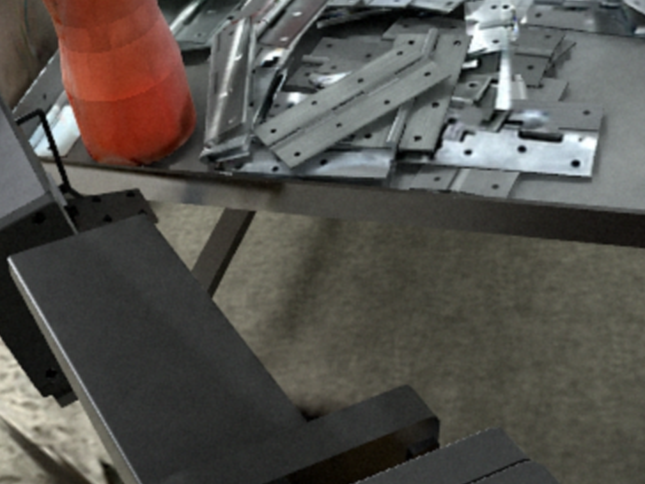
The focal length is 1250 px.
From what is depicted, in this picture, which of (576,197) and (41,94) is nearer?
(576,197)

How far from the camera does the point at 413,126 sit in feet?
2.796

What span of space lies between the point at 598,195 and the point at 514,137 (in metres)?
0.071

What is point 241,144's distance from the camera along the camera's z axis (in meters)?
0.857

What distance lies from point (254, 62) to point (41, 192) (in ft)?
1.603

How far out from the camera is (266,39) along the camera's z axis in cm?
95.2

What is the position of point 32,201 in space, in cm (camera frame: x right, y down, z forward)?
(-10.3, -1.5, 44.2)

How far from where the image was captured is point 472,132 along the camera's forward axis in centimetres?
84.8

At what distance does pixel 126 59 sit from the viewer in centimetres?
84.1

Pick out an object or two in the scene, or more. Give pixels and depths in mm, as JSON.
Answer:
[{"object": "grey metal hinge", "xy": [408, 82], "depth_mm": 868}, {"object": "orange plastic bottle", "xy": [140, 114], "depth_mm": 865}]

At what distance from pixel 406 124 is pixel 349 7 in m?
0.180

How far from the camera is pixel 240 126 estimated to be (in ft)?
2.858

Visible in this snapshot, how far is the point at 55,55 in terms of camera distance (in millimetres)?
967

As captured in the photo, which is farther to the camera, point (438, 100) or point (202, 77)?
point (202, 77)

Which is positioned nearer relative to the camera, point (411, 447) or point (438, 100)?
point (411, 447)

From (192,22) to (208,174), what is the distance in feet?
0.652

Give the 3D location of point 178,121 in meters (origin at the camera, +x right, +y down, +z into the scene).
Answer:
(-0.103, -0.086, 0.889)

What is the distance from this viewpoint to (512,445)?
13.9 cm
